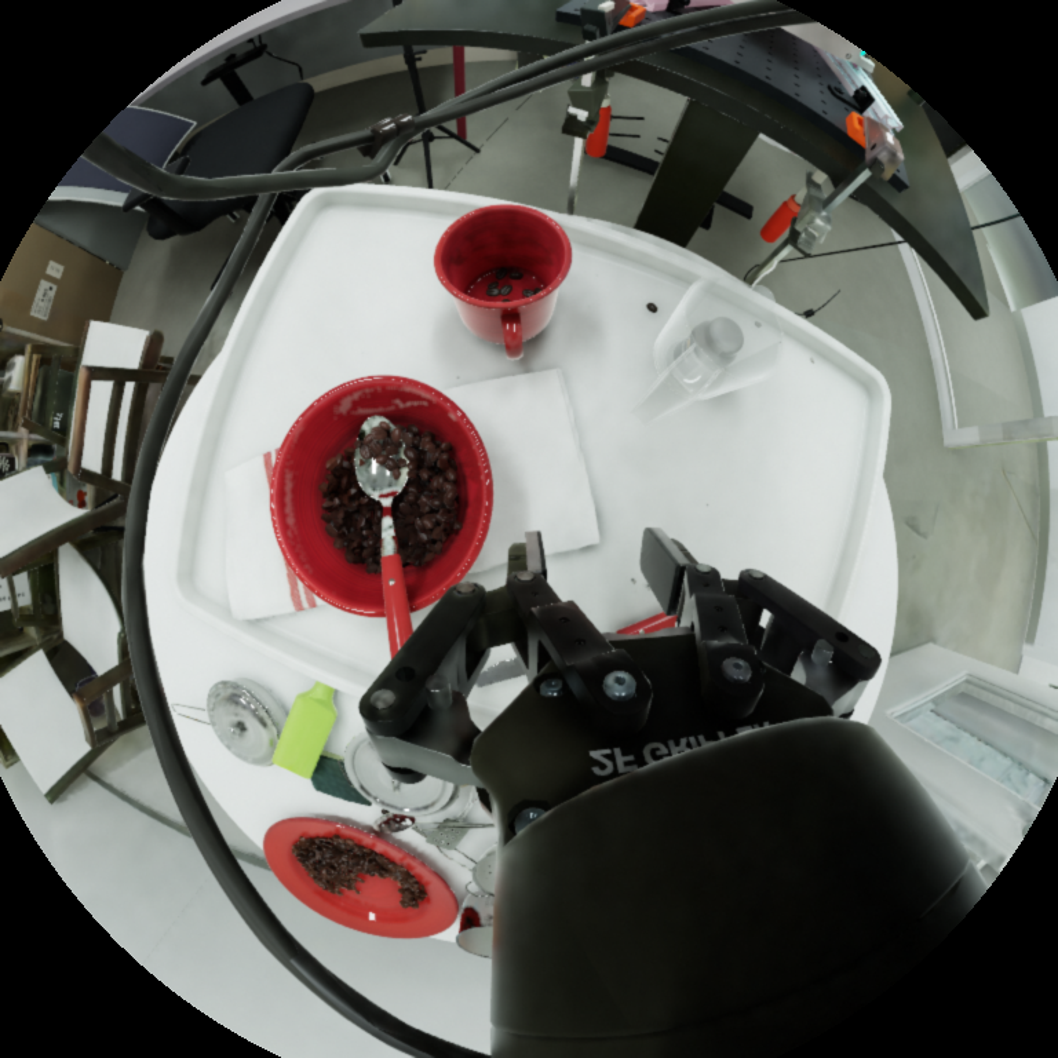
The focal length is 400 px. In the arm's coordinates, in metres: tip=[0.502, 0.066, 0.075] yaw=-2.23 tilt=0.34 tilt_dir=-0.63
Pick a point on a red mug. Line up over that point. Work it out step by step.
Red mug: pixel (470, 265)
Where the gripper would land: (561, 529)
Error right in the image ~ -0.067 m
Error up in the image ~ 0.216 m
Image right, in the arm's axes = (cos(yaw), sin(yaw)) = (cos(-2.23), sin(-2.23)) = (-0.612, -0.790)
Image up, in the arm's axes = (-sin(yaw), cos(yaw)) = (0.790, -0.612)
Move = error right * image right + error up * image up = -0.067 * (-0.612, -0.790) + 0.216 * (0.790, -0.612) = (0.212, -0.079) m
Target = tip + move = (0.502, 0.066) + (0.212, -0.079) = (0.714, -0.013) m
Distance to move = sqrt(0.212**2 + (-0.079)**2) = 0.226 m
Lined up before the move (within 0.02 m)? 0.226 >= 0.02, so no
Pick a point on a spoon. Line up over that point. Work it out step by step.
Spoon: pixel (369, 475)
Where the gripper would land: (561, 529)
Error right in the image ~ -0.144 m
Error up in the image ~ 0.045 m
Image right, in the arm's axes = (cos(yaw), sin(yaw)) = (cos(-2.23), sin(-2.23)) = (-0.612, -0.790)
Image up, in the arm's axes = (-sin(yaw), cos(yaw)) = (0.790, -0.612)
Move = error right * image right + error up * image up = -0.144 * (-0.612, -0.790) + 0.045 * (0.790, -0.612) = (0.124, 0.086) m
Target = tip + move = (0.502, 0.066) + (0.124, 0.086) = (0.626, 0.152) m
Distance to move = sqrt(0.124**2 + 0.086**2) = 0.151 m
Lined up before the move (within 0.02 m)? 0.151 >= 0.02, so no
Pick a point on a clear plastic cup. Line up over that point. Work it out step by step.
Clear plastic cup: pixel (751, 316)
Where the gripper would land: (561, 529)
Error right in the image ~ 0.146 m
Error up in the image ~ 0.163 m
Image right, in the arm's axes = (cos(yaw), sin(yaw)) = (cos(-2.23), sin(-2.23)) = (-0.612, -0.790)
Image up, in the arm's axes = (-sin(yaw), cos(yaw)) = (0.790, -0.612)
Move = error right * image right + error up * image up = 0.146 * (-0.612, -0.790) + 0.163 * (0.790, -0.612) = (0.039, -0.215) m
Target = tip + move = (0.502, 0.066) + (0.039, -0.215) = (0.541, -0.149) m
Distance to move = sqrt(0.039**2 + (-0.215)**2) = 0.219 m
Lined up before the move (within 0.02 m)? 0.219 >= 0.02, so no
